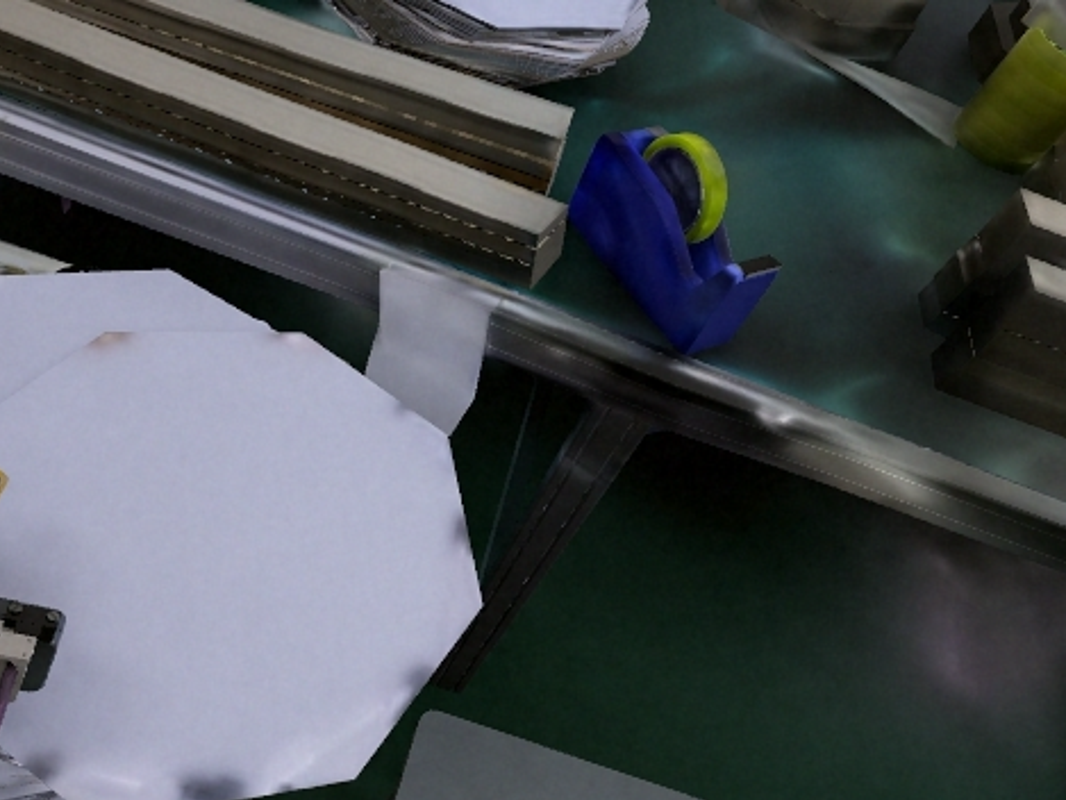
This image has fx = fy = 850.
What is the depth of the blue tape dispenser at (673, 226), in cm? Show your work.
Real span ~ 21.0 cm
Edge pixels: (604, 134), (743, 320)
Span in the image = sqrt((743 - 604)**2 + (320 - 134)**2) = 232 px
Distance from the camera = focal length * real span / span in the image = 850 * 21.0 / 232 = 76.9 cm
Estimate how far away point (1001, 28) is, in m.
1.299
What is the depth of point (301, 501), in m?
0.623
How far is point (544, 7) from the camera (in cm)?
89.1
